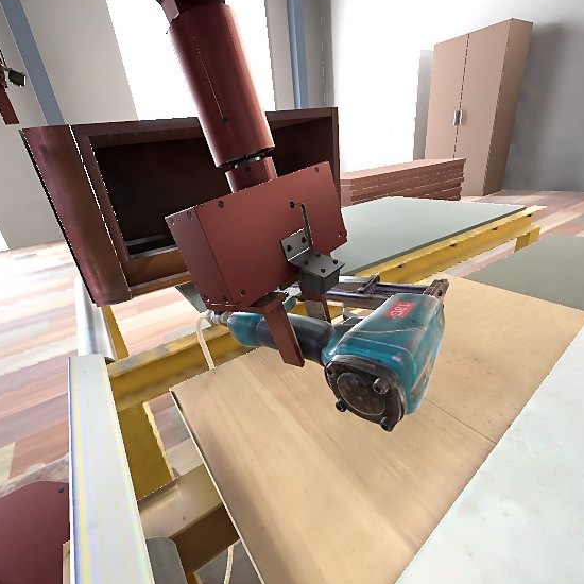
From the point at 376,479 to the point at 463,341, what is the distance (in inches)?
9.19

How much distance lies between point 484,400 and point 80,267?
642 millimetres

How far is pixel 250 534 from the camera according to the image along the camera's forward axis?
0.215m

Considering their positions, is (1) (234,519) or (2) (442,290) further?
(2) (442,290)

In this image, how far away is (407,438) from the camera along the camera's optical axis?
277mm

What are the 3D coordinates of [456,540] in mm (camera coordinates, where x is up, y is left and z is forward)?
(-139, -91, 172)

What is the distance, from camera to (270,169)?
9.28 inches

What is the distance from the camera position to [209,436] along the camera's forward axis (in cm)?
29.6

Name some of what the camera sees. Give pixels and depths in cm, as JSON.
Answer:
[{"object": "teal pneumatic nail gun", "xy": [375, 350], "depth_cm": 21.2}, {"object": "grey green board", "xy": [399, 224], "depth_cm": 106.8}]

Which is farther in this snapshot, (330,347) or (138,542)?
(330,347)

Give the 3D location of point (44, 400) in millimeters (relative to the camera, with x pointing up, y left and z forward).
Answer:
(-472, 1076, 1314)

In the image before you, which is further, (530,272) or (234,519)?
(530,272)

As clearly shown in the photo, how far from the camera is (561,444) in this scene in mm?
221

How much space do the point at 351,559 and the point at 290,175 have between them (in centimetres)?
27.0

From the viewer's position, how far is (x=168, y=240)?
0.885 meters

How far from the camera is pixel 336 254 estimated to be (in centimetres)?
84.9

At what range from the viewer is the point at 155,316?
6.435 ft

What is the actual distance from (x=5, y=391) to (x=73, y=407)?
5.930 feet
